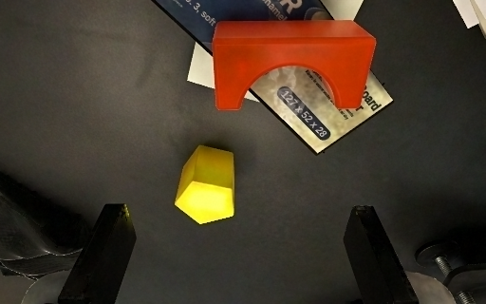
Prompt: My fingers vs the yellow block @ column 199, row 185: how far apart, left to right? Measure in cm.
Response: 2.6 left

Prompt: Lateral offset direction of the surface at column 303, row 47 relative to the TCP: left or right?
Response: right

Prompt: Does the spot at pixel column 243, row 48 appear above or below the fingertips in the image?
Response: above

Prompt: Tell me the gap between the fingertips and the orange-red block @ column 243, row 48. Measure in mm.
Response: 59

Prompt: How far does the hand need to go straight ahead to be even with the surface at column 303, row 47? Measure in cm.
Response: 2.1

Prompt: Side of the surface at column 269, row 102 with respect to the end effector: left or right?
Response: right

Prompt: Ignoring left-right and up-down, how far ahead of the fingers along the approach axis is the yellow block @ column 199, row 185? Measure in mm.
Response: 49

